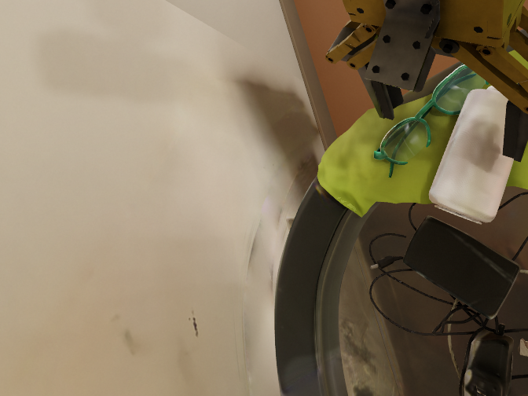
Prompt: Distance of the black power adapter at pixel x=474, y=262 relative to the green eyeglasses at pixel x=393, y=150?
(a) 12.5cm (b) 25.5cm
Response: a

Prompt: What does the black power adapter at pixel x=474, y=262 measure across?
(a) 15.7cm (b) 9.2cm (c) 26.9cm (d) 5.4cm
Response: d

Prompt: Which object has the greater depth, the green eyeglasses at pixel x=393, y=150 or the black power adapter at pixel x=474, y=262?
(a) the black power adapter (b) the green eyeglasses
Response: b

